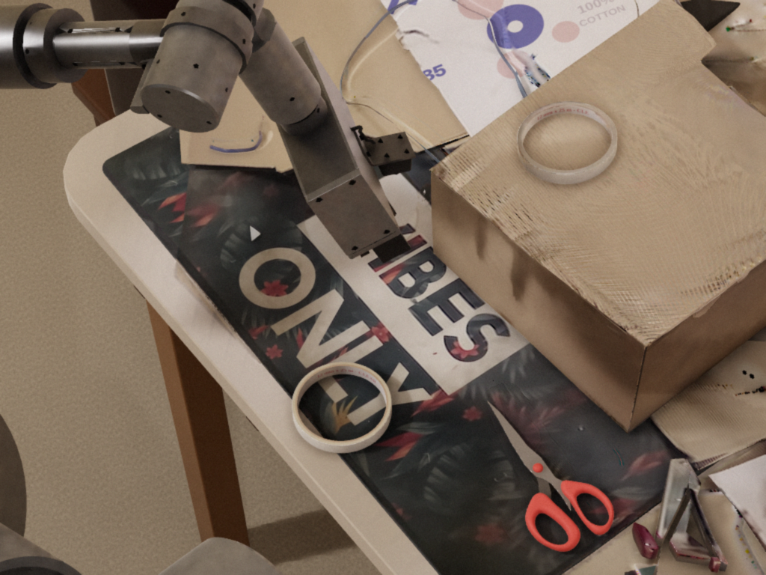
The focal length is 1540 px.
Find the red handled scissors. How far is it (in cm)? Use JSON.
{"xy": [544, 480], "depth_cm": 126.1}
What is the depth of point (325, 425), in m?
1.301
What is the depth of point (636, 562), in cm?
122.1
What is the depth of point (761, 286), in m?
1.276
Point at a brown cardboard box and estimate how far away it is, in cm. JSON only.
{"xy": [629, 325], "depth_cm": 120.2}
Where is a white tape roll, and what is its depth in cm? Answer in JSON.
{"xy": [315, 376], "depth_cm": 132.0}
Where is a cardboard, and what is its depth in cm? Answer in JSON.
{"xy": [728, 391], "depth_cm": 131.4}
